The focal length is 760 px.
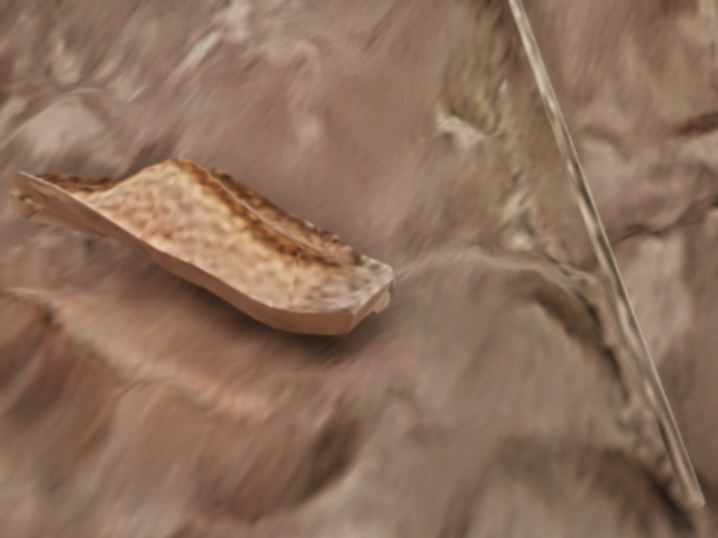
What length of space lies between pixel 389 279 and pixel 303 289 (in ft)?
0.054

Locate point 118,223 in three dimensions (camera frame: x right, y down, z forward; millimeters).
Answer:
(-48, -9, 152)

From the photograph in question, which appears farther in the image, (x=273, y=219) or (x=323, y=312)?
(x=273, y=219)

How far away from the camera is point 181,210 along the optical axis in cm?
15.1

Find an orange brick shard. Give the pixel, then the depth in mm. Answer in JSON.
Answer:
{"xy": [263, 250], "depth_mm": 149}

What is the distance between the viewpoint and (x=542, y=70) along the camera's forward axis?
0.188 meters

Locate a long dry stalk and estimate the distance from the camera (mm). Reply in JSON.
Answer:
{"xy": [690, 487], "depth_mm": 119}

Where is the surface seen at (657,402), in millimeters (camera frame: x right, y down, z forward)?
(51, 23, 129)

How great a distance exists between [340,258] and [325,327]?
1.5 centimetres

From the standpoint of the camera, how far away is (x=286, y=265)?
0.148m

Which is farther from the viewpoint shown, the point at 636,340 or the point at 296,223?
the point at 296,223

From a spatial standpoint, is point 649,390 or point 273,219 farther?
point 273,219

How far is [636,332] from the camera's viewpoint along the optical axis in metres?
0.138

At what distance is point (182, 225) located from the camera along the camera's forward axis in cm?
15.0

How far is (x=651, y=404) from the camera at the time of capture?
0.130 metres

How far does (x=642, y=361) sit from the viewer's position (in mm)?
134

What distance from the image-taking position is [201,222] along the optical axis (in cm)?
14.9

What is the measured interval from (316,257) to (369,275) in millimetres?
11
